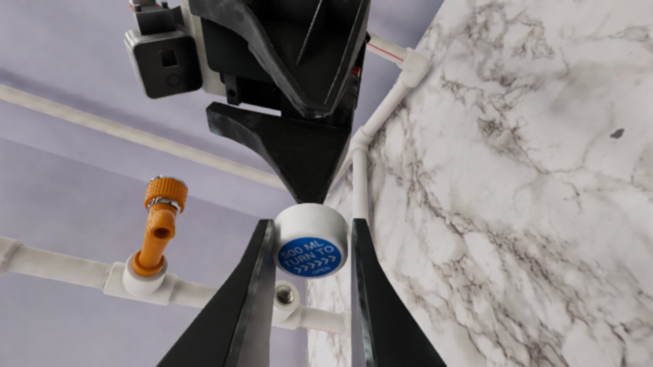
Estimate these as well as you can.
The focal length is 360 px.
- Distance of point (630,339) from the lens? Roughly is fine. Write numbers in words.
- twenty-three centimetres
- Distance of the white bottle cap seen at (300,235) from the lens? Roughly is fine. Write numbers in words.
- thirteen centimetres
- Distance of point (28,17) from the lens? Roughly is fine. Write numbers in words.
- sixty-five centimetres
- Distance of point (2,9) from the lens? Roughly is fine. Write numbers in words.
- sixty-four centimetres
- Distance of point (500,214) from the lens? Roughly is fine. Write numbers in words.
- thirty-six centimetres
